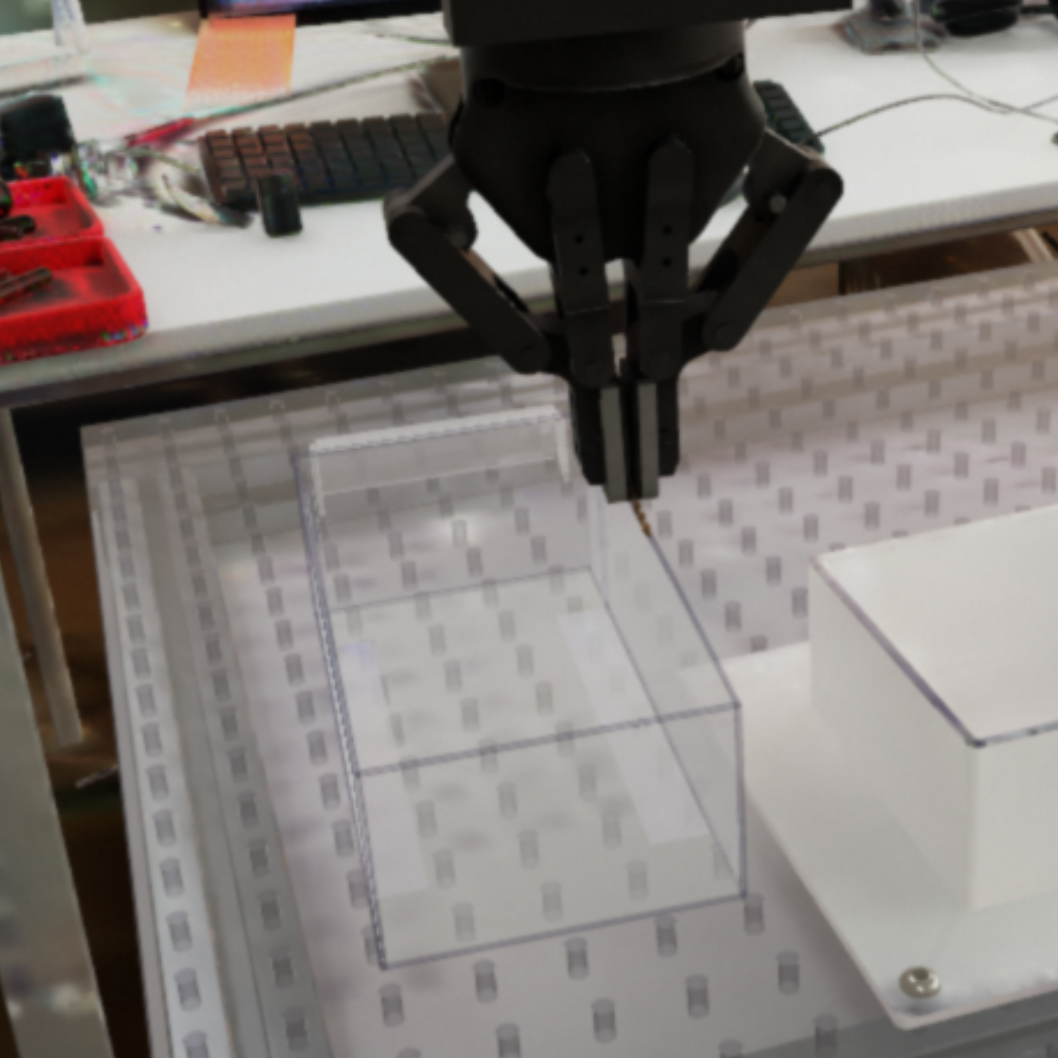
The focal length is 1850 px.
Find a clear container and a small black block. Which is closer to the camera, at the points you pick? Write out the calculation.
Clear container: at (511, 694), depth ≈ 59.5 cm
Small black block: at (273, 211), depth ≈ 121.6 cm
Depths: 59.5 < 121.6
Answer: clear container
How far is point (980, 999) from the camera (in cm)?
45.5
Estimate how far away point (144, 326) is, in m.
1.07
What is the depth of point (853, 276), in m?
1.82
